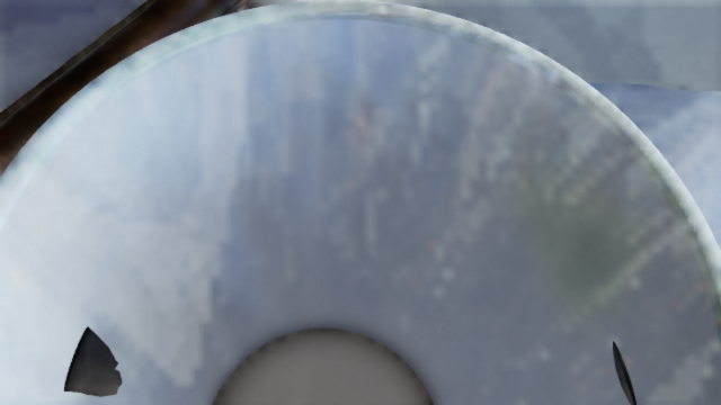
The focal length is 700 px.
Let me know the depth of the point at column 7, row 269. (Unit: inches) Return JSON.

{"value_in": 3.2}

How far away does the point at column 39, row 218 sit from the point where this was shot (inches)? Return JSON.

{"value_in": 3.4}

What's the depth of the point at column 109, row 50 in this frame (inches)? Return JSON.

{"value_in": 9.0}

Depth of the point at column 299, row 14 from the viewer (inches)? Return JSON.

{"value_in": 3.8}

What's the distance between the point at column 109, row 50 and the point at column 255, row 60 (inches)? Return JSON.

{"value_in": 5.8}

